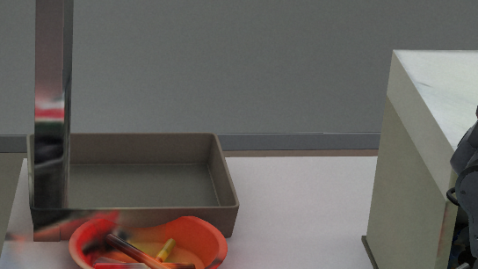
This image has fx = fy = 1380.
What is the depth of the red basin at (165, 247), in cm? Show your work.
Physical span ≈ 19.2 cm
Edge pixels: (72, 259), (226, 255)
Span in pixels = √((226 - 72)² + (259 - 255)²) = 154 px
Distance from the camera = focal length × physical span / span in pixels = 1380 × 19.2 / 154 = 172.1 cm
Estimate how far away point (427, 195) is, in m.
1.57
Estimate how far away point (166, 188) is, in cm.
194.9
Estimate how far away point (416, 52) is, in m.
1.71
